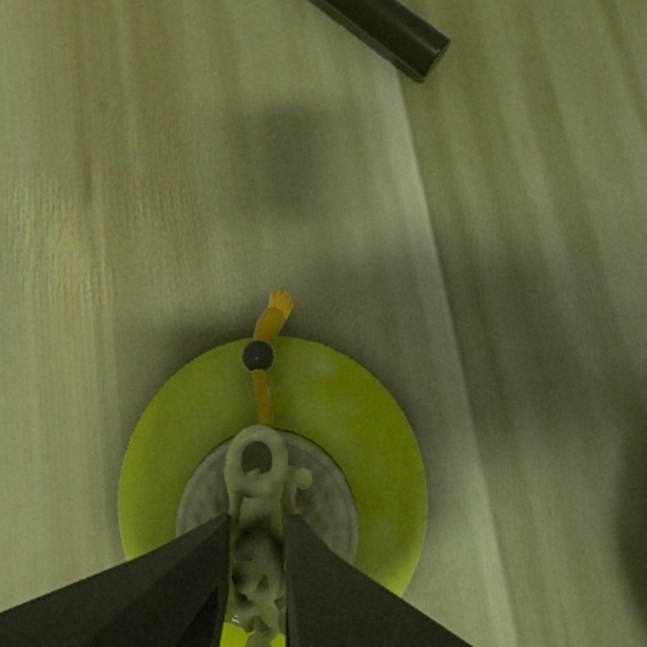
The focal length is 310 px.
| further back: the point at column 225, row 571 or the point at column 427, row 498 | the point at column 427, row 498 |
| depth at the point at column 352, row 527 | 3.6 in |
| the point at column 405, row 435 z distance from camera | 4.2 in |
